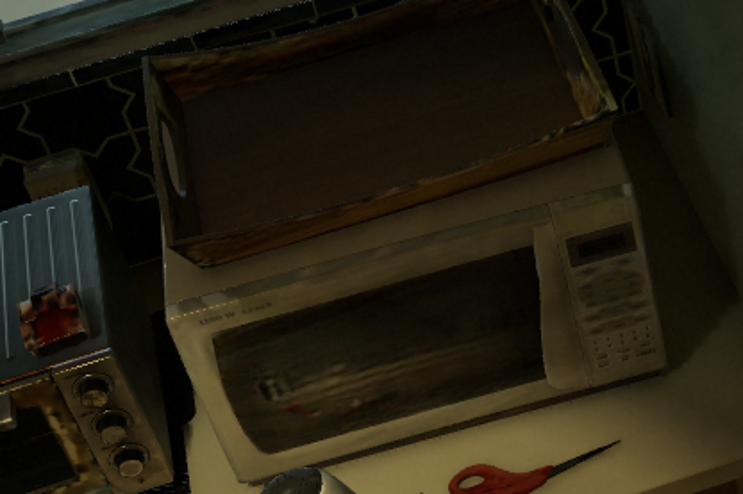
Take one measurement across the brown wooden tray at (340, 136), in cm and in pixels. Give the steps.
Real size ≈ 50.8 cm
Edge pixels: (153, 169), (587, 42)
Size in the image = sqrt((587 - 153)^2 + (169 - 42)^2) = 452 px
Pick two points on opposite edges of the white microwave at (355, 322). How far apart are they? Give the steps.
Real size ≈ 51.9 cm
Edge pixels: (180, 357), (649, 266)
Size in the image = sqrt((649 - 180)^2 + (357 - 266)^2) = 478 px
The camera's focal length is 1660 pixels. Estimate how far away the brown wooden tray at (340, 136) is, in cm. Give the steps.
Distance from the camera = focal length * real size / size in the image = 1660 * 50.8 / 452 = 186.6 cm
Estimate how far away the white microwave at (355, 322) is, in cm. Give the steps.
Distance from the camera = focal length * real size / size in the image = 1660 * 51.9 / 478 = 180.2 cm
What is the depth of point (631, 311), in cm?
188.2
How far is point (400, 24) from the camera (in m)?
2.05
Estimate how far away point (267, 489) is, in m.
1.53
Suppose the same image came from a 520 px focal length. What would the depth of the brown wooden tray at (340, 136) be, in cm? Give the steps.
Distance from the camera = focal length * real size / size in the image = 520 * 50.8 / 452 = 58.4 cm
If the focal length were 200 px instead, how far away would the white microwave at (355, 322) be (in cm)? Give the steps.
Distance from the camera = focal length * real size / size in the image = 200 * 51.9 / 478 = 21.7 cm
